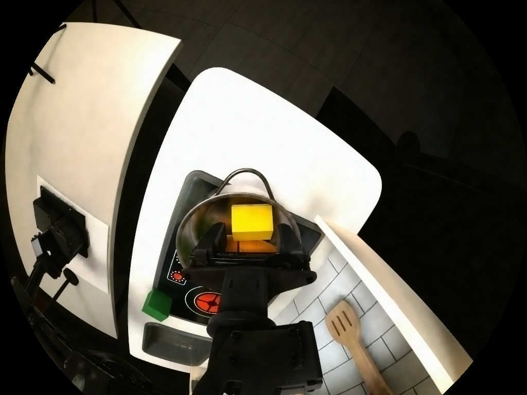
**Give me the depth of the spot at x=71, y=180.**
25.7 cm.

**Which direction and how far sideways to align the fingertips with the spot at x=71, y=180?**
43.2 cm left.

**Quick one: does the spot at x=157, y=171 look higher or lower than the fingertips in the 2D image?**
Higher.

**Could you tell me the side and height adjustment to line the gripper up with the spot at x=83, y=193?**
39.8 cm left, then 0.7 cm up.

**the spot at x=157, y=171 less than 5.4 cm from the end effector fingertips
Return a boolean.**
False

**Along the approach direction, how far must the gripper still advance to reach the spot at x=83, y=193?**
10.3 cm.

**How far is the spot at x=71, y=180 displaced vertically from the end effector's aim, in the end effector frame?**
4.1 cm up.

